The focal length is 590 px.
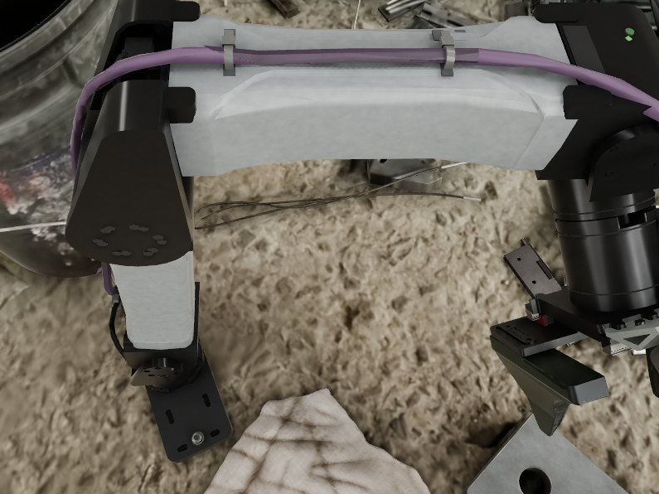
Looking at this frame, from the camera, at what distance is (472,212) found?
0.738m

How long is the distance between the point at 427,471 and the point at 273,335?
216mm

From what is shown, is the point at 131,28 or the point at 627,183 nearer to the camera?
the point at 131,28

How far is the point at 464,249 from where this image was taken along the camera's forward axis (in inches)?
28.16

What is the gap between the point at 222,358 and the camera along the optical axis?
662 millimetres

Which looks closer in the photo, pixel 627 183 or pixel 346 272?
pixel 627 183

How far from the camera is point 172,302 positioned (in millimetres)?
441

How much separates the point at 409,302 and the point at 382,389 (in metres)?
0.106

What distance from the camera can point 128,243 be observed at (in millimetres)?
307

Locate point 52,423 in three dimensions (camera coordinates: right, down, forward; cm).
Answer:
(-29.7, 18.9, 63.5)

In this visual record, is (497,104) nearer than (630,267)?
Yes

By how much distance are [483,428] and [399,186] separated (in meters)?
0.302

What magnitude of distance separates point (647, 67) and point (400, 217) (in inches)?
18.70

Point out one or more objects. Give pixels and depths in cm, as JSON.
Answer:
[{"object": "dark steel hinge", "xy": [522, 268], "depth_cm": 69.2}]

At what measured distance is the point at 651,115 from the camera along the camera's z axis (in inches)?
10.23

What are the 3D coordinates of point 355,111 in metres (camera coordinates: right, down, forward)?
(0.011, -0.060, 0.257)

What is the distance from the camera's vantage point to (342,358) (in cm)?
65.9

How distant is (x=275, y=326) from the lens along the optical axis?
0.678m
